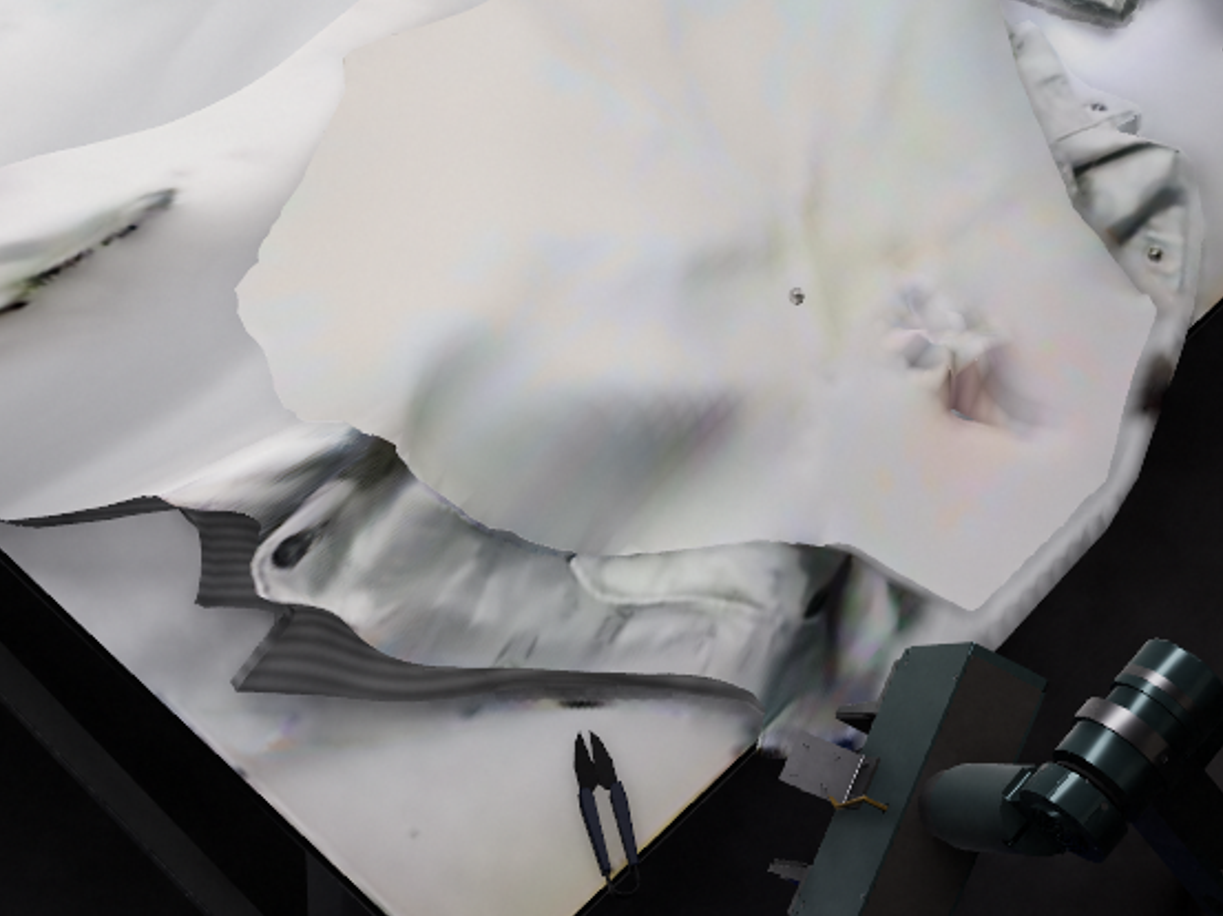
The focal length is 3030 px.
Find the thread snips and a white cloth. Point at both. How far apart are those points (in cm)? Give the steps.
Thread snips: pixel (589, 771), depth ≈ 182.2 cm
White cloth: pixel (861, 198), depth ≈ 192.5 cm
Offset across the image ≈ 39.5 cm
Depth offset = 192.5 − 182.2 = 10.3 cm
Straight-line distance = √(offset across the image² + depth offset²) = √(39.5² + 10.3²) = 40.8 cm
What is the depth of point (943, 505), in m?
1.880
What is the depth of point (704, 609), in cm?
182.6
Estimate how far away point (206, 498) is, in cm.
172.9
